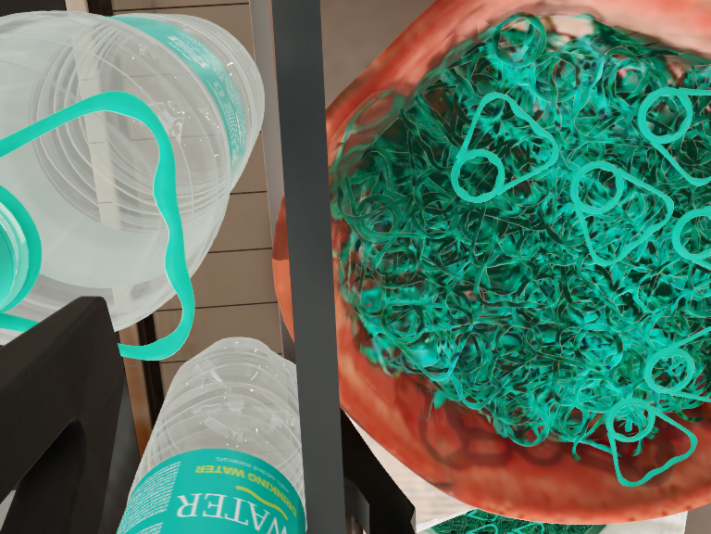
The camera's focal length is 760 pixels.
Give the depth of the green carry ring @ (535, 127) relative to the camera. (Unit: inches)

17.8 inches

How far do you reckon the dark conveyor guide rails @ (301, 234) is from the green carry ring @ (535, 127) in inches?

7.6 inches

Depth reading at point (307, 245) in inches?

12.9 inches

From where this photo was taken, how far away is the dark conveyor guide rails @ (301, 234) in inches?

12.8 inches

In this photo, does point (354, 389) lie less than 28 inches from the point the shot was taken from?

yes

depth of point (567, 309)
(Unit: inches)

20.7 inches

